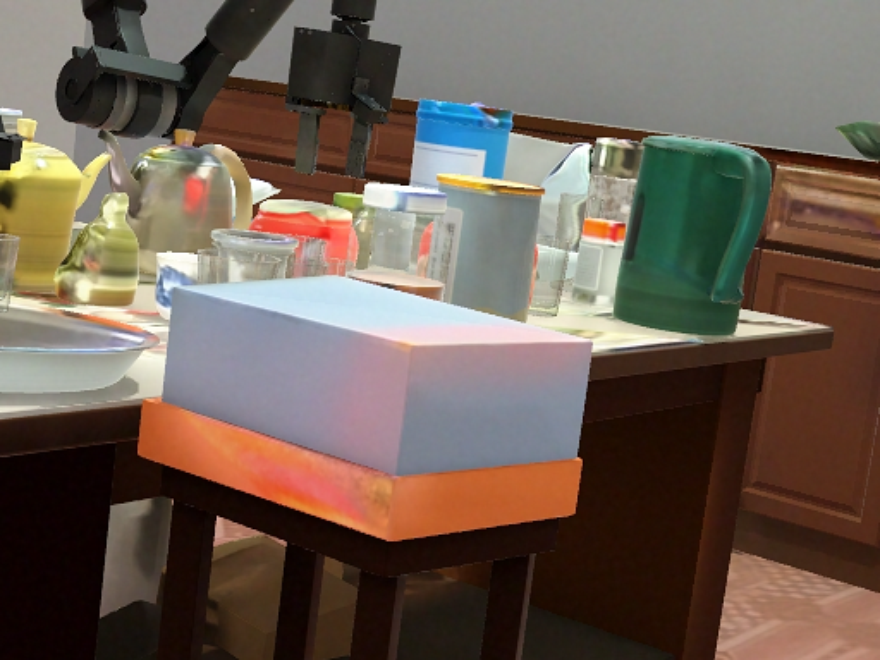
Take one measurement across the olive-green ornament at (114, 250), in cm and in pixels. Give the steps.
True size ≈ 6.3 cm
Edge pixels: (70, 250), (139, 250)
Size in pixels = 139 − 70 = 69 px
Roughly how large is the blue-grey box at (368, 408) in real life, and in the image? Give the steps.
True size ≈ 28.0 cm
Edge pixels: (165, 357), (582, 463)
Size in pixels = √((582 − 165)² + (463 − 357)²) = 430 px
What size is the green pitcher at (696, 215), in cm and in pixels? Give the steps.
True size ≈ 21.9 cm
Edge pixels: (675, 333), (710, 141)
Size in pixels = √((710 − 675)² + (333 − 141)²) = 195 px
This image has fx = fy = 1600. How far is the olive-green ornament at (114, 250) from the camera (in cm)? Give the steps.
Depth = focal length × true size ÷ size in pixels = 1600 × 6.3 ÷ 69 = 146.1 cm
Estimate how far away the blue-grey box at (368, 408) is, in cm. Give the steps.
Depth = focal length × true size ÷ size in pixels = 1600 × 28.0 ÷ 430 = 104.2 cm
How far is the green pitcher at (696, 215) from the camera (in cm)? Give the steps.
Depth = focal length × true size ÷ size in pixels = 1600 × 21.9 ÷ 195 = 179.7 cm
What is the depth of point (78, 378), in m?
1.090
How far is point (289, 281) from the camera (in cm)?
112.1
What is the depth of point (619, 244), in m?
1.973
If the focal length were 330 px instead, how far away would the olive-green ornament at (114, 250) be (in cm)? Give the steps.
Depth = focal length × true size ÷ size in pixels = 330 × 6.3 ÷ 69 = 30.1 cm
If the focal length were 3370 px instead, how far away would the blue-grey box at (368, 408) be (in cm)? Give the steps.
Depth = focal length × true size ÷ size in pixels = 3370 × 28.0 ÷ 430 = 219.4 cm
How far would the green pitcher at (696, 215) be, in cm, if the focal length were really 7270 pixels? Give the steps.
Depth = focal length × true size ÷ size in pixels = 7270 × 21.9 ÷ 195 = 816.5 cm
